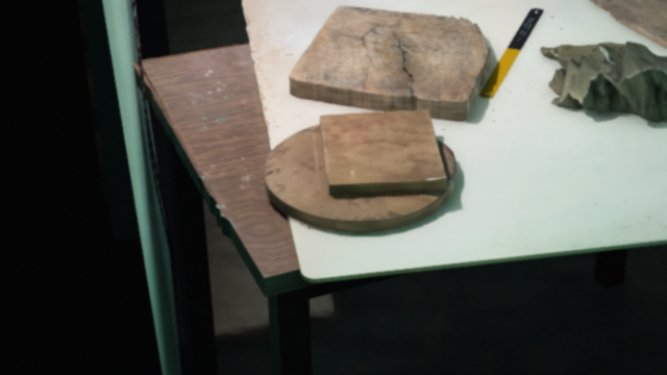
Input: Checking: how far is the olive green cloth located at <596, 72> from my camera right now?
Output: 7 feet
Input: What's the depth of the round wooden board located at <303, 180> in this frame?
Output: 6 feet
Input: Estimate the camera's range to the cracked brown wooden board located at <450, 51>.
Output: 7 feet
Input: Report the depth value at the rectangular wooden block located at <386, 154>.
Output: 6 feet
